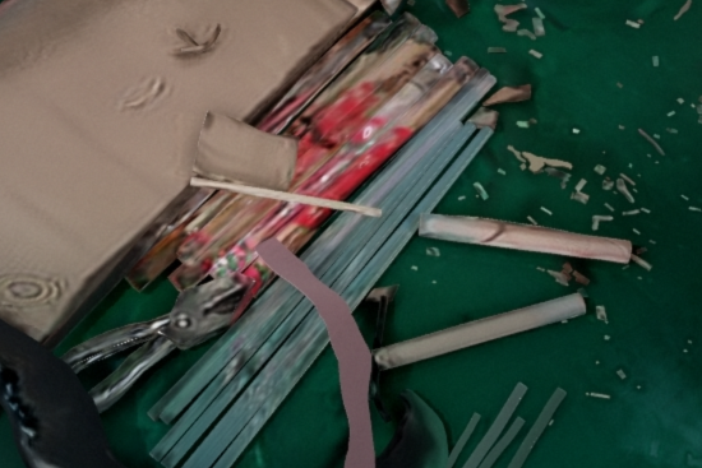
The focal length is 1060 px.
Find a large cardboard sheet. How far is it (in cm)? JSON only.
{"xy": [77, 52], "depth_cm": 70.7}
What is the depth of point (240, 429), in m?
0.607
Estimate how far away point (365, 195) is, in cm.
66.3
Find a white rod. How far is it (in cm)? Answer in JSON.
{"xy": [543, 315], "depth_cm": 61.8}
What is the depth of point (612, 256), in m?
0.634
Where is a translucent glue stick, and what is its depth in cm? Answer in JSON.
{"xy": [222, 397], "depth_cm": 61.3}
